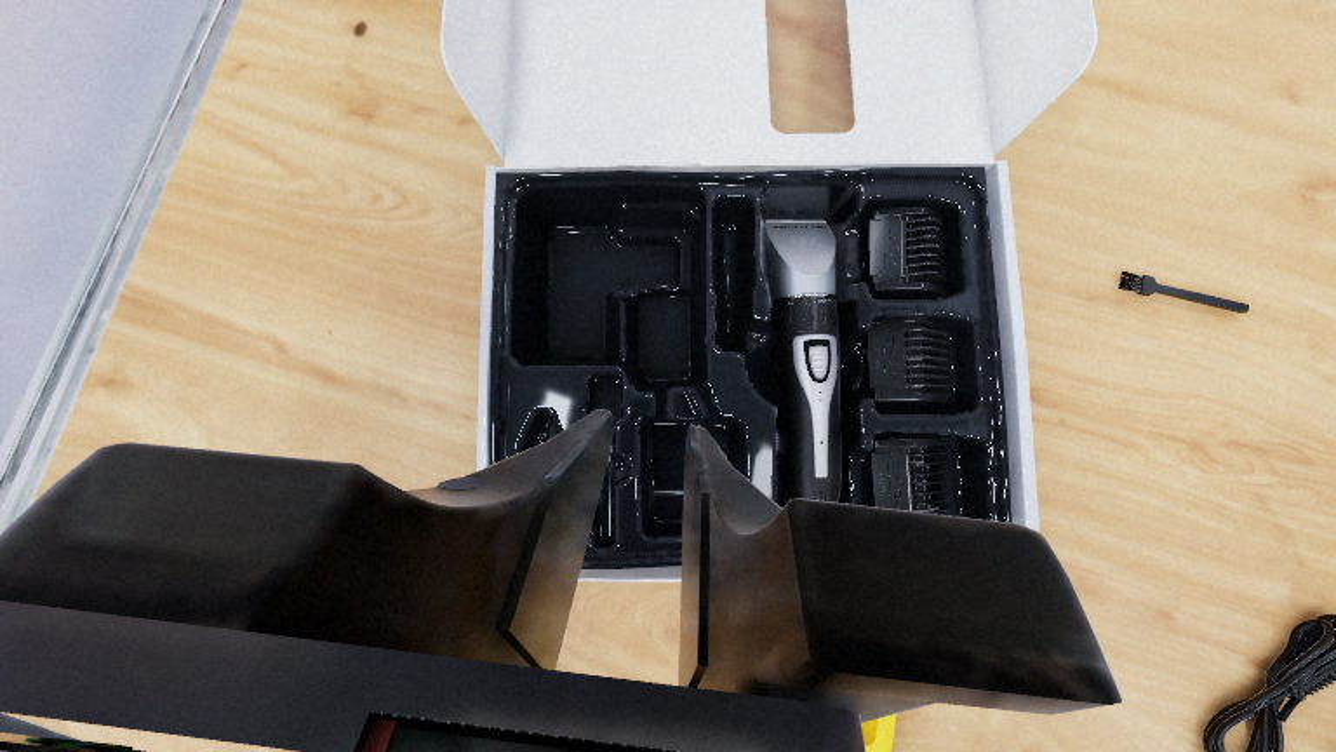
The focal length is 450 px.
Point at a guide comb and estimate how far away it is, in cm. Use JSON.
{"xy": [922, 234], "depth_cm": 25.1}
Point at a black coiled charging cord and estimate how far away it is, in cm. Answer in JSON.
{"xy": [1307, 655], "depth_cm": 26.0}
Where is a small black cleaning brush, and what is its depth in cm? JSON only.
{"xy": [1147, 286], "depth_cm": 29.0}
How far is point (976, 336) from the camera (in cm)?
23.9
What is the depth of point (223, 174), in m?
0.305
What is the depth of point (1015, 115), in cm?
22.7
